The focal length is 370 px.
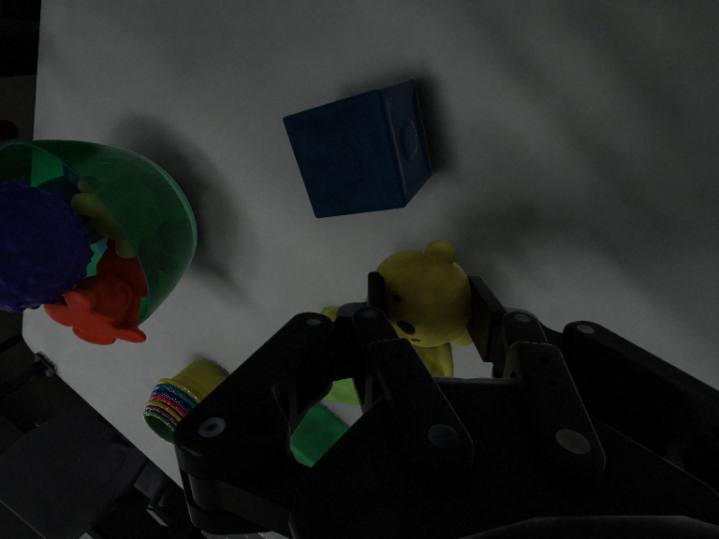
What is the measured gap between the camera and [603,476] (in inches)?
2.80

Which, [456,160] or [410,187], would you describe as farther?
[456,160]

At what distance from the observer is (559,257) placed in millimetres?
213

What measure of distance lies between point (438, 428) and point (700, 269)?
198 mm

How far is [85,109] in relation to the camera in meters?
0.32

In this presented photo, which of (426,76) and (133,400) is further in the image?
(133,400)

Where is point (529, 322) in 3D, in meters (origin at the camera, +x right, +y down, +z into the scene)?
(0.057, 0.018, 0.122)

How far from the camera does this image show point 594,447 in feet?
0.23

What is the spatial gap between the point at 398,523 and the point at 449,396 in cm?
3.5

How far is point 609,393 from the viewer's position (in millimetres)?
117

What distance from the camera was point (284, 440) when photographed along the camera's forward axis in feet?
0.25

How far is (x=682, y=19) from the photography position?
0.482 ft

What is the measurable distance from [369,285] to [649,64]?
0.15 meters

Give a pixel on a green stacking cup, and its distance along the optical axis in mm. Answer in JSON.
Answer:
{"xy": [159, 423], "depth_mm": 427}

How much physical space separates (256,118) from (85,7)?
153 millimetres

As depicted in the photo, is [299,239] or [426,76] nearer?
[426,76]

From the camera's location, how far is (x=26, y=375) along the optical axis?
678mm

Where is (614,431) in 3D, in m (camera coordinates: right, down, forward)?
(0.057, 0.036, 0.082)
